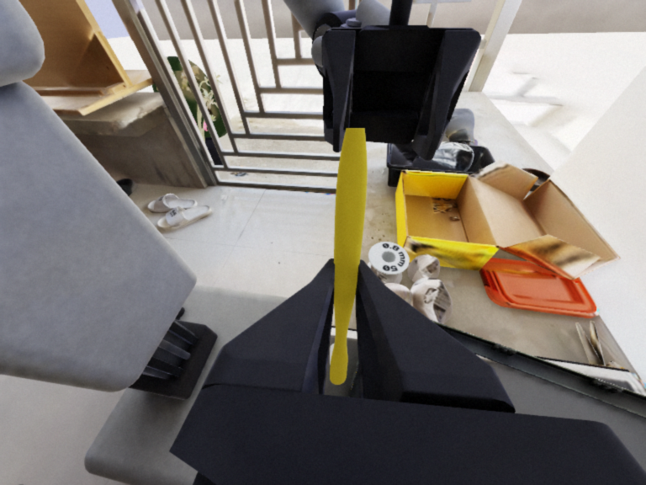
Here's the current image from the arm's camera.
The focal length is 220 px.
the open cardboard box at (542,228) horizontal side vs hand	right
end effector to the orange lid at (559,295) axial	14.6 cm
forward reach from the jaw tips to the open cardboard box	26.2 cm
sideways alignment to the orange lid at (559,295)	right 29.8 cm
